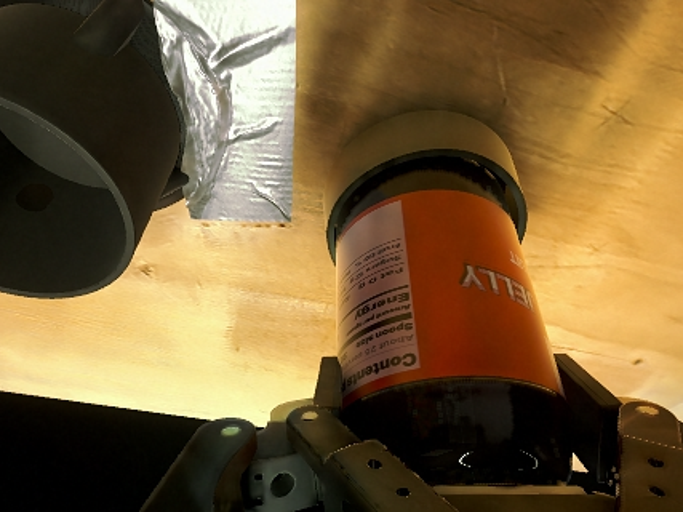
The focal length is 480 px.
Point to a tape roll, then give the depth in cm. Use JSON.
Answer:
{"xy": [418, 143], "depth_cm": 17.5}

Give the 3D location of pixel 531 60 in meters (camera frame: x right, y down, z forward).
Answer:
(0.070, -0.072, 0.177)

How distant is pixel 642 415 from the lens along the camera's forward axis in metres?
0.113

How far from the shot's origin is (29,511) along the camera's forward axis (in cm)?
52.0

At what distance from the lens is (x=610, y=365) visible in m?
0.304

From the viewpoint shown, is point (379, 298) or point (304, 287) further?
point (304, 287)

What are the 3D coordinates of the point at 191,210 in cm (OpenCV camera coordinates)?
(-7.0, -2.1, 22.3)

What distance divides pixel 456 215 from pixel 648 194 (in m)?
0.116

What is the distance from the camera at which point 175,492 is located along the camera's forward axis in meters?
0.090

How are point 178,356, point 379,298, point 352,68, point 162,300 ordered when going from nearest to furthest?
point 379,298 → point 352,68 → point 162,300 → point 178,356

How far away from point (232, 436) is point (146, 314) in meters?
0.188

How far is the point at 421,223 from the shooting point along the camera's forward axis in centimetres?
15.8

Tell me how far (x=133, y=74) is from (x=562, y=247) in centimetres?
20.3

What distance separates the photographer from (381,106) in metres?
0.189

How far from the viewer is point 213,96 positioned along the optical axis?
18.2cm

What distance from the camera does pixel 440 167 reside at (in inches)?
6.86

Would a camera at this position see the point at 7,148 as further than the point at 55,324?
No

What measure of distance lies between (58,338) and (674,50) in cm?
33.9
